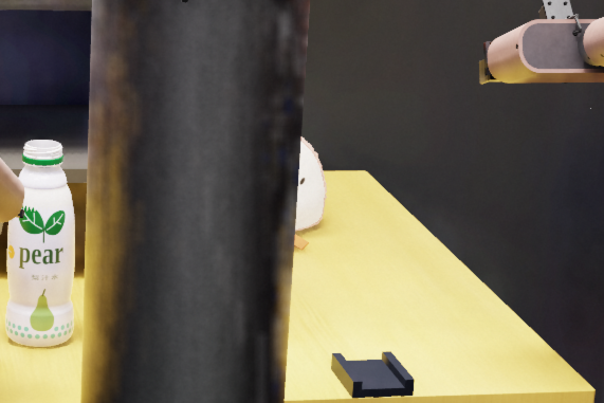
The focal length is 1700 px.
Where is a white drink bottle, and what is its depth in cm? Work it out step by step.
Location: (30, 267)
Edges: (39, 346), (42, 139)
Apparent size = sqrt((42 - 39)^2 + (346 - 139)^2) = 207 px
Real size: about 20.4 cm
Depth = focal length * real size / apparent size = 1700 * 20.4 / 207 = 167.5 cm
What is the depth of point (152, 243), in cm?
120.0
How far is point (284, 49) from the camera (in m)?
1.182
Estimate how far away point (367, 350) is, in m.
1.716
